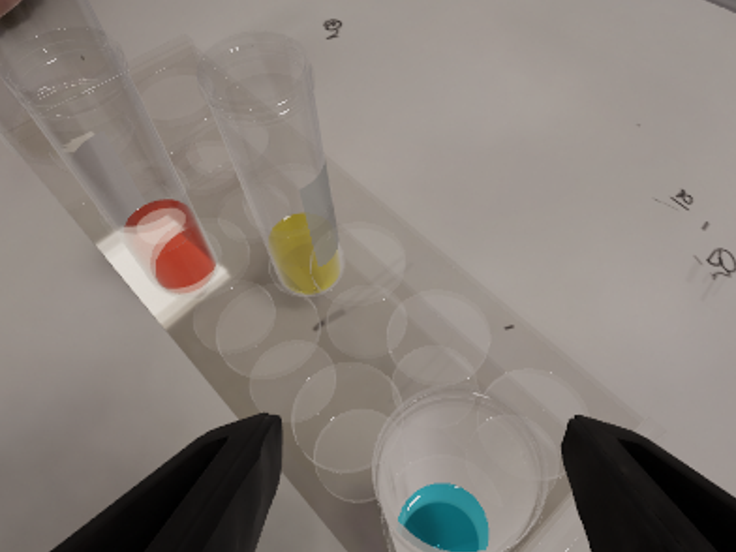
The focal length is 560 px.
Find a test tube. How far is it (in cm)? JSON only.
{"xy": [468, 449], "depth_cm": 13.3}
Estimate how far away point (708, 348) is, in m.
0.244
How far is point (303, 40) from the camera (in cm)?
35.4
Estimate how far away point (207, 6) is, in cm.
37.3
